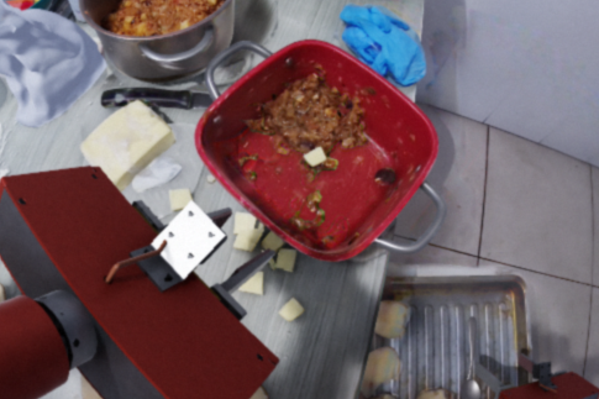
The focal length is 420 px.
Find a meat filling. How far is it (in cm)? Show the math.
Position in the image: (322, 135)
Edges: (280, 153), (335, 89)
Apparent span = sqrt((335 - 280)^2 + (153 - 89)^2) = 84 px
Physical span ≈ 12.2 cm
Depth = focal length * physical span / apparent span = 420 * 12.2 / 84 = 61.0 cm
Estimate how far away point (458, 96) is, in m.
1.726
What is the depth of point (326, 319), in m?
0.496
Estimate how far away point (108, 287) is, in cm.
17.8
